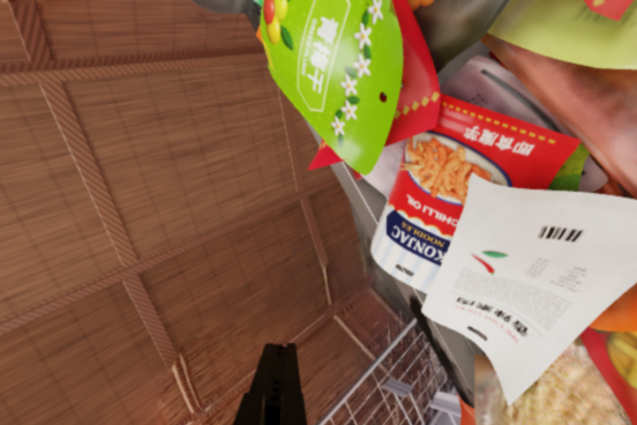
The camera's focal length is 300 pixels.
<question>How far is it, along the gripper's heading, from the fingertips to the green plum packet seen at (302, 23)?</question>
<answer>It's 14.3 cm.</answer>
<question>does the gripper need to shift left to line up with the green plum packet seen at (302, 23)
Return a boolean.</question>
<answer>False</answer>
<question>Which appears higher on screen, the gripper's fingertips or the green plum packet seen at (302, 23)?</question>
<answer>In the photo, the green plum packet seen at (302, 23) appears higher than the gripper's fingertips.</answer>
